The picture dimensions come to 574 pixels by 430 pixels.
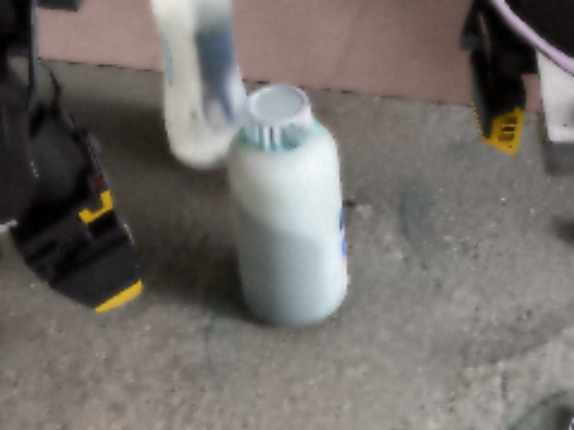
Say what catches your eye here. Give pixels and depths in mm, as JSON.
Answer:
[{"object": "white plastic bottle", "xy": [214, 101], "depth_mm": 1282}]

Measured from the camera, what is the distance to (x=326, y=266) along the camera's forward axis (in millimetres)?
1158

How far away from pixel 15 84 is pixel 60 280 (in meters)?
0.132

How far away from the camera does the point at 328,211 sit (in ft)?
3.713

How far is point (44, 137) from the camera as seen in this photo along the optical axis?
1.061 meters

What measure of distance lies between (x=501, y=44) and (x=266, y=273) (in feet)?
0.749

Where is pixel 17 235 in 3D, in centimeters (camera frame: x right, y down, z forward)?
(-17.1, 1.3, 108.1)

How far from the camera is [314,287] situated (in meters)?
1.164

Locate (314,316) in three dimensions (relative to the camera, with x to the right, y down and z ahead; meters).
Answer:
(0.019, 0.070, 1.181)

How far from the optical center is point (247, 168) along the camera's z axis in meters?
1.105

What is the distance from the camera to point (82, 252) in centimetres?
108.1

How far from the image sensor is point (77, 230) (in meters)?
1.072

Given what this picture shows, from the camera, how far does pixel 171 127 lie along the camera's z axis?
1.309 metres
